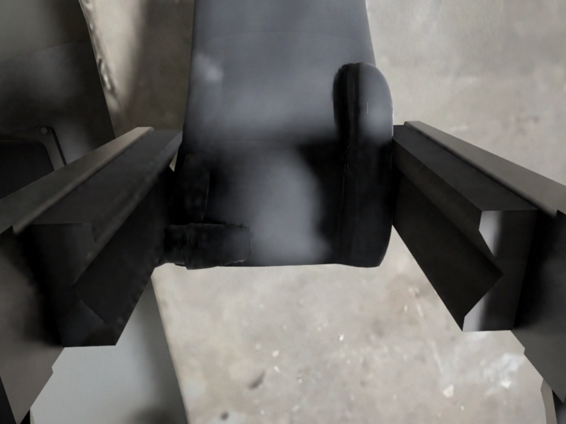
Q1. hey which is further back, the surface at [86, 172] or the surface at [17, 50]
A1. surface at [17, 50]

Q2. hey which is further back, the surface at [153, 164] or the surface at [369, 335]
A2. surface at [369, 335]

Q3. hey which is further back, the surface at [67, 189] or the surface at [394, 340]
A3. surface at [394, 340]

